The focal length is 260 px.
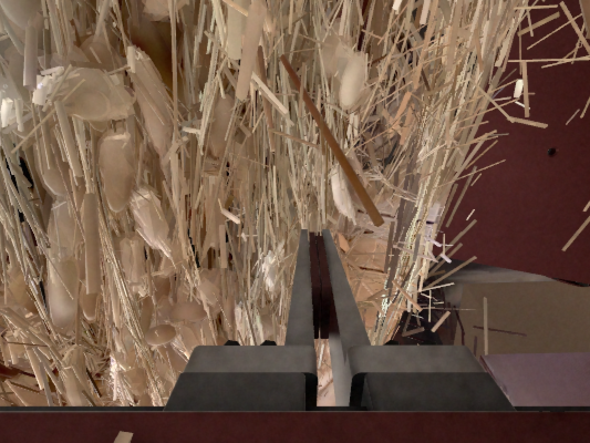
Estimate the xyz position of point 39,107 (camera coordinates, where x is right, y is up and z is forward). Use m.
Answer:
(-0.082, 0.037, 0.086)

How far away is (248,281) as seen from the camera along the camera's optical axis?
16.4 cm

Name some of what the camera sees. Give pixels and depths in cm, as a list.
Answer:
- flat grass stalk [205, 246]: 14.4 cm

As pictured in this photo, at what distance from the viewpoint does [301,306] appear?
7.3 cm

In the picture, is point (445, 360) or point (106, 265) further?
point (106, 265)

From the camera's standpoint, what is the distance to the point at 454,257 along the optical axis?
38.5 cm

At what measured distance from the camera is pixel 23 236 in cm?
13.4

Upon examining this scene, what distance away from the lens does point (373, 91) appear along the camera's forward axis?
0.11 m

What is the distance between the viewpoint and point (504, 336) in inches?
23.52

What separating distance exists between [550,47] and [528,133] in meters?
0.09

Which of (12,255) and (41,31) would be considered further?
(12,255)

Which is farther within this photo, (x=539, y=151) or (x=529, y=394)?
(x=529, y=394)

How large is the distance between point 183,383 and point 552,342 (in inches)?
32.82

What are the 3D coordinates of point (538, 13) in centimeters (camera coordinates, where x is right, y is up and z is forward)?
(25.3, 21.4, 25.9)

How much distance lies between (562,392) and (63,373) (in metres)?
0.63

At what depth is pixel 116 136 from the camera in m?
0.11

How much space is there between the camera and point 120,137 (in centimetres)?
10.8

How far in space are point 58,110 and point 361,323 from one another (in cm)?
10.4
